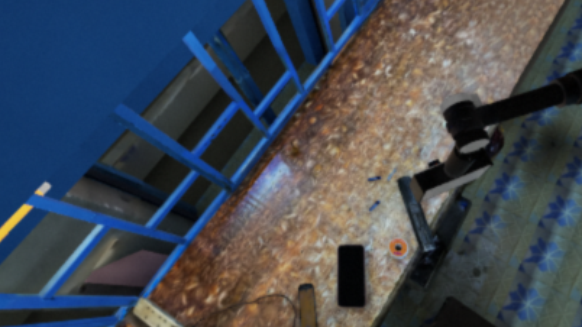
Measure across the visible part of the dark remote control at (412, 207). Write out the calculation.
Real size ≈ 22.3 cm
Edge pixels: (402, 176), (428, 250)
Size in pixels = √((428 - 402)² + (250 - 176)²) = 78 px
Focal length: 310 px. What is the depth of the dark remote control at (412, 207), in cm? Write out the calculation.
Distance = focal length × real size / size in pixels = 310 × 22.3 / 78 = 88.6 cm
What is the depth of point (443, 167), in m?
0.633
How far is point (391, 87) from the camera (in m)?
1.096
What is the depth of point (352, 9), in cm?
195.4
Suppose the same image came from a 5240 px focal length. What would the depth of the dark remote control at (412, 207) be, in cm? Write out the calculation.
Distance = focal length × real size / size in pixels = 5240 × 22.3 / 78 = 1498.1 cm
